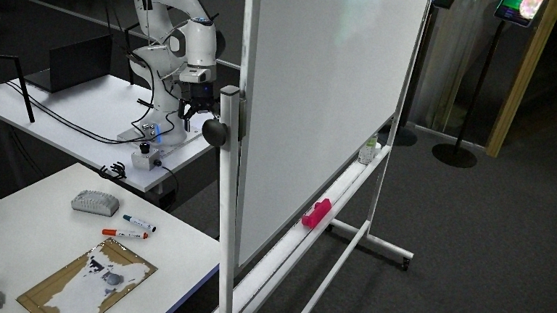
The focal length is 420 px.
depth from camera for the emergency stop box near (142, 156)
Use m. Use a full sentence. The range from the camera to the emergency stop box near (142, 156) is 1.56 meters.
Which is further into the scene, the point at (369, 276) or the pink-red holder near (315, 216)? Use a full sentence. Depth comparison of the point at (369, 276) and the pink-red holder near (315, 216): the farther is the point at (369, 276).
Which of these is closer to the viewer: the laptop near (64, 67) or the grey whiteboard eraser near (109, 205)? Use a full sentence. When the laptop near (64, 67) and the grey whiteboard eraser near (109, 205) are compared by distance to the camera, the closer is the grey whiteboard eraser.
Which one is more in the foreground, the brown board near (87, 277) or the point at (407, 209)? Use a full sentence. In the depth comparison of the brown board near (87, 277) and the point at (407, 209), the closer one is the brown board near (87, 277).
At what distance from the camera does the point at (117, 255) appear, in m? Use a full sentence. The range from the camera to the point at (117, 255) is 1.25 meters.
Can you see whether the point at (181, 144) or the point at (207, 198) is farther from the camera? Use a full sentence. Between the point at (181, 144) and the point at (207, 198), the object deeper in the scene is the point at (207, 198).
